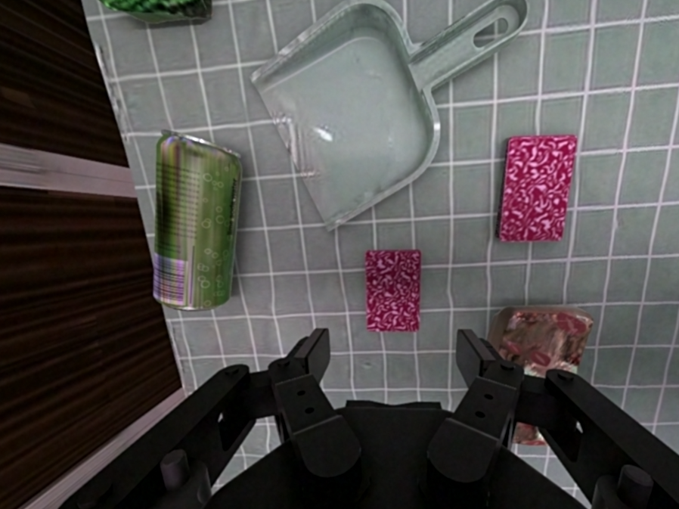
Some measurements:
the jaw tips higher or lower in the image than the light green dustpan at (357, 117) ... lower
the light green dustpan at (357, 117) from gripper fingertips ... 8.1 in
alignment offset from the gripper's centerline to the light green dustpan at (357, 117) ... left by 1.3 in, up by 6.4 in
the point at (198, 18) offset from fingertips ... left by 6.6 in, up by 9.4 in, forward by 4.7 in
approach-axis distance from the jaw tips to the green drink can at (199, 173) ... 2.7 in
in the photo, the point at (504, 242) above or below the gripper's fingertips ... above
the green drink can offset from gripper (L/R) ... left by 6.0 in
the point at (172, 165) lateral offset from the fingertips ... left by 6.6 in
